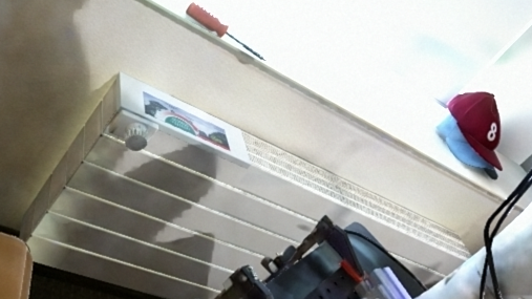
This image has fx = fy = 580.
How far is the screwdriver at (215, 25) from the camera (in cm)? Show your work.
Physical size ≈ 18.6 cm
Opposite edges: (188, 6), (265, 60)
Apparent size = √((265 − 188)² + (60 − 6)²) = 94 px
Distance = focal length × physical size ÷ apparent size = 580 × 18.6 ÷ 94 = 114.8 cm
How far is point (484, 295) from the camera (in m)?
0.578
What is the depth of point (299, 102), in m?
1.291
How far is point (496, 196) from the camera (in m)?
1.617
